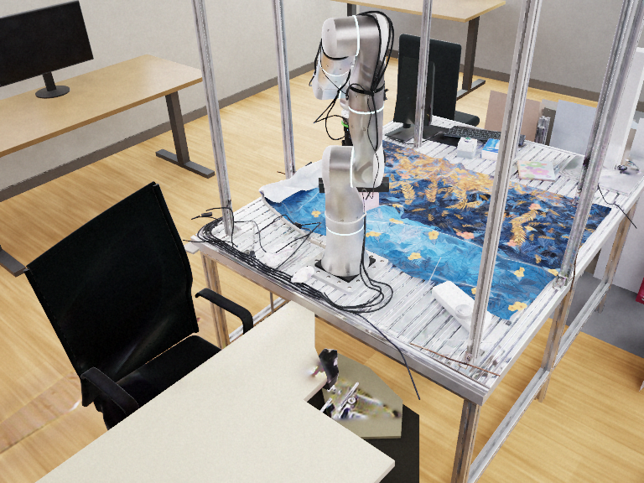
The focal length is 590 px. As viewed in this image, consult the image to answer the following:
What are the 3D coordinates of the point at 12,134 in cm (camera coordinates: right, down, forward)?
(-161.9, -56.0, 308.2)

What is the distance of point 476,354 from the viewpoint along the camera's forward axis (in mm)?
1650

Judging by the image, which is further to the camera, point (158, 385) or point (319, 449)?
point (158, 385)

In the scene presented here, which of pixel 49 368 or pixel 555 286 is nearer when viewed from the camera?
pixel 555 286

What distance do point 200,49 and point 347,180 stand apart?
0.61 metres

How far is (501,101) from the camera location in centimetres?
301.7

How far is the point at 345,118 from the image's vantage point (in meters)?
2.11

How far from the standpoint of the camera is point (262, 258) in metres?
2.08

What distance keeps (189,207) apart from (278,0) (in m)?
1.95

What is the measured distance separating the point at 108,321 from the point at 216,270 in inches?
21.42

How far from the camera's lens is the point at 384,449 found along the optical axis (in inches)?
60.68

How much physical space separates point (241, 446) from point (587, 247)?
1372mm

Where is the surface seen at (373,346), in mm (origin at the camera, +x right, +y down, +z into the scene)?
(158, 323, 1805)

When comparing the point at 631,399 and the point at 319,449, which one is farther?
the point at 631,399

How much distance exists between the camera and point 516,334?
5.679 ft

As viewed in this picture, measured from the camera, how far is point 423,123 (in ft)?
8.87

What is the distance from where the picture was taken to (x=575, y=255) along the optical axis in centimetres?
183.2
